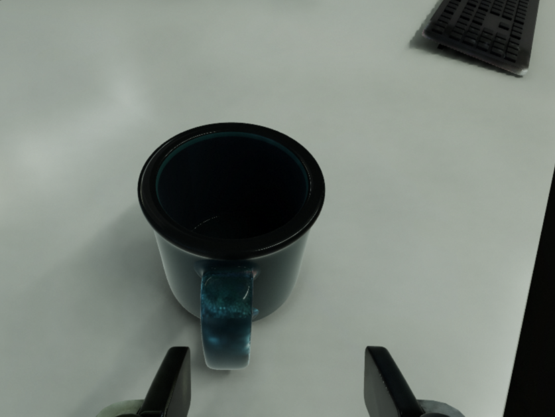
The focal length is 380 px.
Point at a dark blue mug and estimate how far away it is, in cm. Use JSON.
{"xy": [227, 204], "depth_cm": 28.6}
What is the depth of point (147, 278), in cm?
26.8
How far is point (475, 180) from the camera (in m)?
0.357
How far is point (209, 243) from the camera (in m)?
0.178
